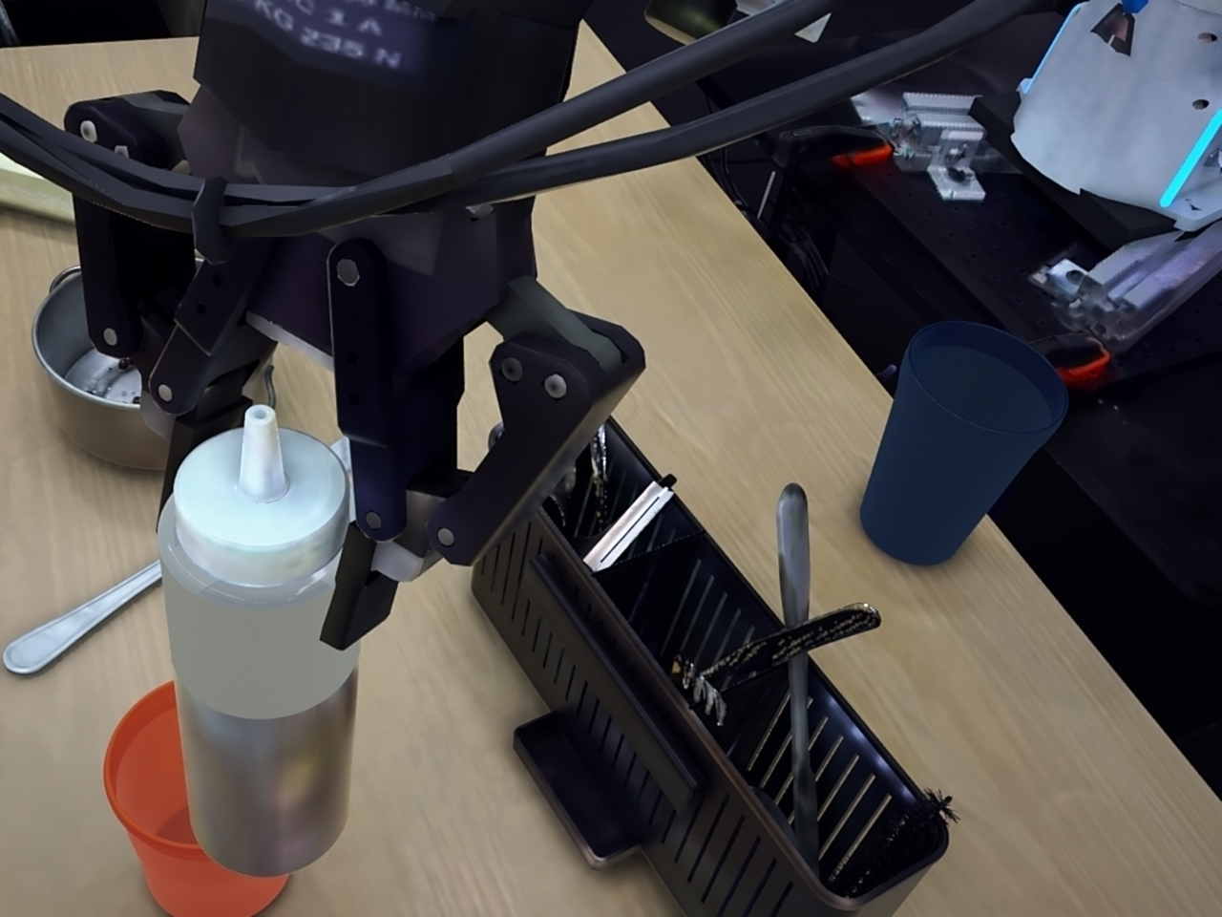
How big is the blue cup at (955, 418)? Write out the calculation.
Physical span ≈ 13.5 cm
Edge pixels: (864, 530), (1021, 339)
Apparent span = √((1021 − 864)² + (530 − 339)²) = 247 px
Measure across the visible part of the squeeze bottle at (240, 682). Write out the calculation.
Physical span ≈ 4.7 cm
Edge pixels: (174, 690), (358, 669)
Apparent span = √((358 − 174)² + (690 − 669)²) = 185 px
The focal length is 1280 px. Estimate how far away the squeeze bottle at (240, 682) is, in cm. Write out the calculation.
Distance from the camera = focal length × physical span / apparent span = 1280 × 4.7 / 185 = 32.5 cm
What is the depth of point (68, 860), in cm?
52.0
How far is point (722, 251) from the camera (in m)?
0.895
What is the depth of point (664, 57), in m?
0.160
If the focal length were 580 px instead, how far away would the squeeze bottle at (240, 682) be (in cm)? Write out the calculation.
Distance from the camera = focal length × physical span / apparent span = 580 × 4.7 / 185 = 14.7 cm
